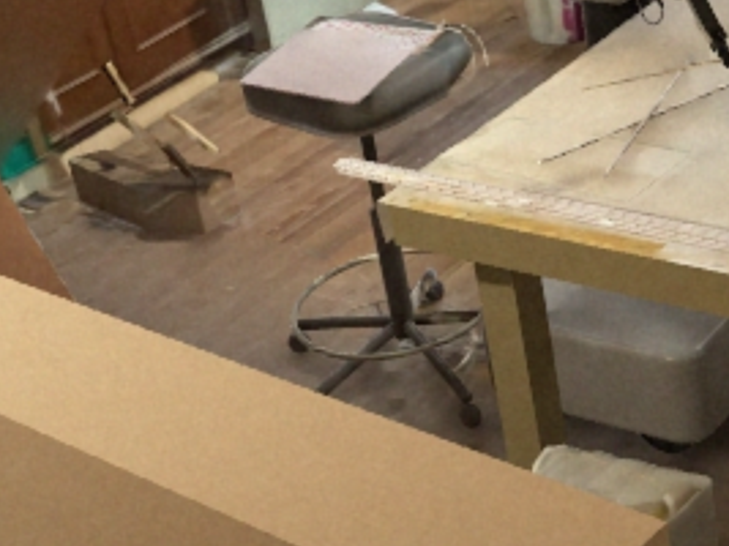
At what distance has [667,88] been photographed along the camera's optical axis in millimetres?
2886

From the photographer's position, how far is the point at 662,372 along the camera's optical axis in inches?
136.57

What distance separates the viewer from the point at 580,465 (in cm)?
244.6

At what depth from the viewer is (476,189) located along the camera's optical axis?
8.876 ft

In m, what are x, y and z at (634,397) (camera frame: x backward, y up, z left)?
(-3.548, -0.240, -0.521)

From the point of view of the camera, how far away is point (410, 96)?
3668 mm

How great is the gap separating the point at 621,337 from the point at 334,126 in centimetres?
69.2

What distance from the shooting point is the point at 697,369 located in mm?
3457

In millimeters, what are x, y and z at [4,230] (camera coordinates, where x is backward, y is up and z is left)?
(-2839, 62, 532)

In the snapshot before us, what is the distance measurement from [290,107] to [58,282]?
0.927m

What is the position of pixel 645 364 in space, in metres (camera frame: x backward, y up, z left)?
(-3.486, -0.174, -0.533)

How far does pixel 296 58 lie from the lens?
381.8 cm

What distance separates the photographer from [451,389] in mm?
3842

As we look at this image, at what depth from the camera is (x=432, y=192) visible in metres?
2.731
